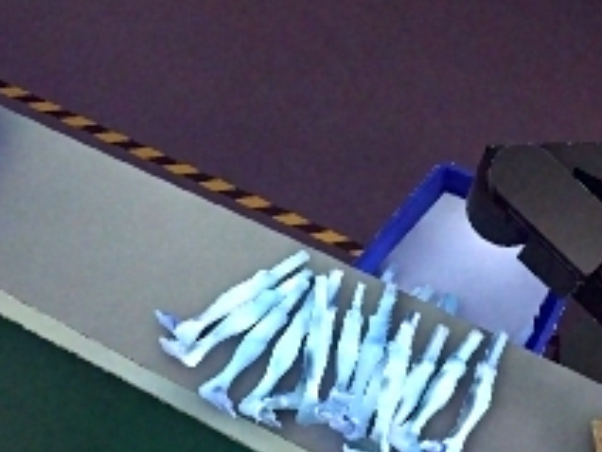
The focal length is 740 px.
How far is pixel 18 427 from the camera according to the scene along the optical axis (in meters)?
1.132

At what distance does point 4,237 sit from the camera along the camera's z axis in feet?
4.452

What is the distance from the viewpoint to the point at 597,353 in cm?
175.1

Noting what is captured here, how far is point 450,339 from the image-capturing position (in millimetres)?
1140

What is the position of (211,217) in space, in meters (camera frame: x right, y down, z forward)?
(-0.144, -0.011, 1.347)

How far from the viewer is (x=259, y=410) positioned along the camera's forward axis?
1.066 m

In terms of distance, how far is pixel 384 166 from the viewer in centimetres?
256.4

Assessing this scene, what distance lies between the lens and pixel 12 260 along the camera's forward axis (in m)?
1.324

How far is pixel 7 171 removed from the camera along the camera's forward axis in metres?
1.453

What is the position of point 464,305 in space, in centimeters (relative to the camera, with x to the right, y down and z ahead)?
(34.1, 16.5, 151.1)

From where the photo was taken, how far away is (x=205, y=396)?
1107 mm
